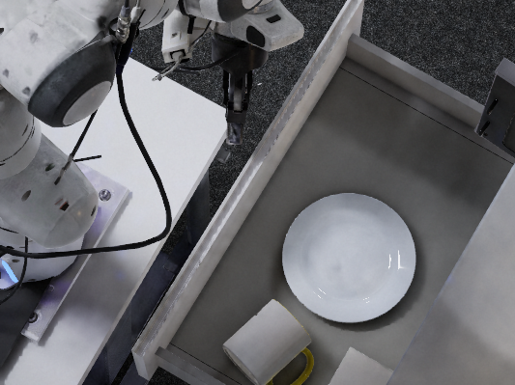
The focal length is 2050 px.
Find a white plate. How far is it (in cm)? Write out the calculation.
Location: (359, 270)
Endpoints: (302, 211), (396, 304)
Span in the image = √((396 − 302)² + (304 − 211)²) = 132 px
Actual span ≈ 18.9 cm
Distance from the camera = focal length × actual span ÷ span in the image = 2050 × 18.9 ÷ 132 = 293.5 cm
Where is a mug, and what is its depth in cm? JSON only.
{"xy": [279, 337], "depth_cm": 280.8}
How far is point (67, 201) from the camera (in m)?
2.469
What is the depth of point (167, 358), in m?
2.808
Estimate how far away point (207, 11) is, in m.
2.540
